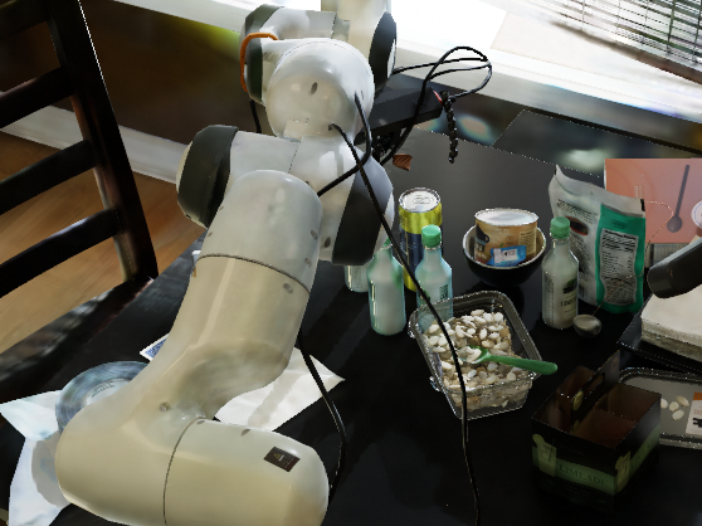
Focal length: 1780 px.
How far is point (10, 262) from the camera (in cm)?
282.9
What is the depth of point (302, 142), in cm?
176.5
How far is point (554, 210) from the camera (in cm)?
238.4
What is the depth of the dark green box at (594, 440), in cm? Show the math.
Actual size ≈ 16.5 cm
Endpoints: (551, 491), (640, 387)
Apparent size = sqrt((640 - 551)^2 + (491 - 387)^2) = 137 px
Depth = focal length * actual size / apparent size = 1780 * 16.5 / 137 = 214.4 cm
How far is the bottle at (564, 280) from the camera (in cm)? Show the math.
Actual size ≈ 4.6 cm
Endpoints: (542, 280), (577, 280)
Apparent size = 577 - 542 = 35 px
Depth = focal length * actual size / apparent size = 1780 * 4.6 / 35 = 233.9 cm
